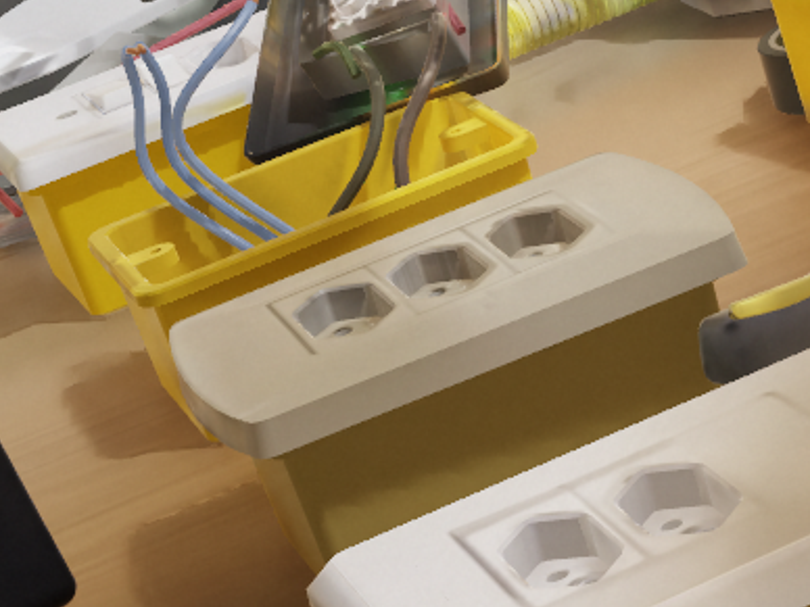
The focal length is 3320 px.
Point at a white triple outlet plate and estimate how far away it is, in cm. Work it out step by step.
Location: (243, 378)
Endpoints: (187, 404), (709, 194)
Size in pixels = √((709 − 187)² + (404 − 194)²) = 563 px
Actual size ≈ 12.1 cm
Distance from the camera = focal length × actual size ÷ size in pixels = 3320 × 12.1 ÷ 563 = 71.4 cm
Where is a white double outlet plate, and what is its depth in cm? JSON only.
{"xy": [541, 591], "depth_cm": 56.3}
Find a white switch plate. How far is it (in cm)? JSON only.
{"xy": [51, 132], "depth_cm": 93.8}
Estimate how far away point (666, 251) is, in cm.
70.0
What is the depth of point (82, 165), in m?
0.920
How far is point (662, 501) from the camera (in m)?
0.600
